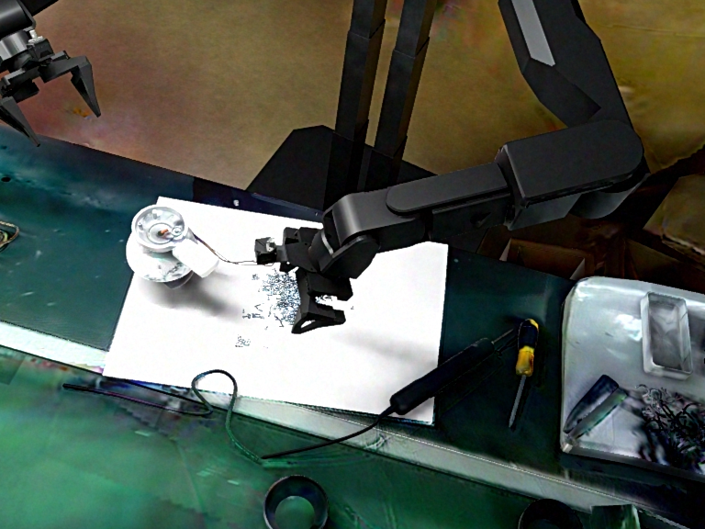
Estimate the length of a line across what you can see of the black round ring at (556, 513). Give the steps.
True size ≈ 7.7 cm
Opposite edges: (522, 513), (576, 513)
Size in pixels = 576 − 522 = 54 px
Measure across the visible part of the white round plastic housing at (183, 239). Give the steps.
True size ≈ 14.2 cm
Opposite edges: (135, 215), (219, 258)
Size in pixels = √((219 − 135)² + (258 − 215)²) = 94 px
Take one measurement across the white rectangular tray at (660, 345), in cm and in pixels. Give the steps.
True size ≈ 7.3 cm
Opposite edges: (642, 337), (689, 334)
Size in pixels = √((689 − 642)² + (337 − 334)²) = 47 px
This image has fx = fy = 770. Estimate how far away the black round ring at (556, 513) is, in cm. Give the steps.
Distance from the camera = focal length × true size / size in pixels = 770 × 7.7 / 54 = 109.8 cm
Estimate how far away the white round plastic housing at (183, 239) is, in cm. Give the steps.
Distance from the camera = focal length × true size / size in pixels = 770 × 14.2 / 94 = 116.3 cm
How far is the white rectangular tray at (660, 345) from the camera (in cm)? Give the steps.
Distance from the camera = focal length × true size / size in pixels = 770 × 7.3 / 47 = 119.6 cm
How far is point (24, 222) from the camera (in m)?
1.268
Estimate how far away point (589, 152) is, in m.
0.926
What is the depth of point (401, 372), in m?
1.185
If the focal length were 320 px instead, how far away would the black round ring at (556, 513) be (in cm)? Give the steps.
Distance from the camera = focal length × true size / size in pixels = 320 × 7.7 / 54 = 45.6 cm
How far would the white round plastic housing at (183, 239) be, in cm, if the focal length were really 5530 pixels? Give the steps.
Distance from the camera = focal length × true size / size in pixels = 5530 × 14.2 / 94 = 835.4 cm
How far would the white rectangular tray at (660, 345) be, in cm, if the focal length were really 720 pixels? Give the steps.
Distance from the camera = focal length × true size / size in pixels = 720 × 7.3 / 47 = 111.8 cm
